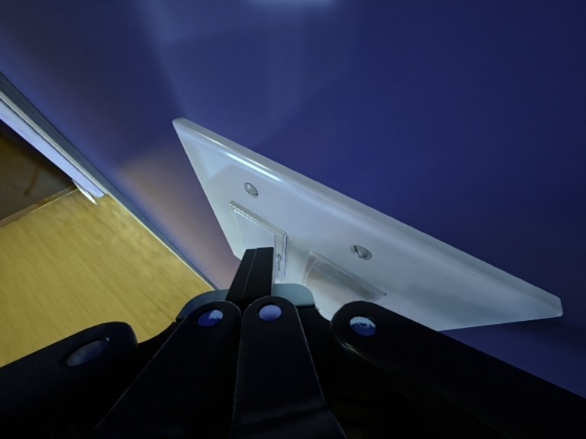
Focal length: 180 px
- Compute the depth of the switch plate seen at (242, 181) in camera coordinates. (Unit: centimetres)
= 7.2
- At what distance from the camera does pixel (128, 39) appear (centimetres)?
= 6.1
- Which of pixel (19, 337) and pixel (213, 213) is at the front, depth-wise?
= pixel (213, 213)
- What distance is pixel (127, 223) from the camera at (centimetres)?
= 149.3
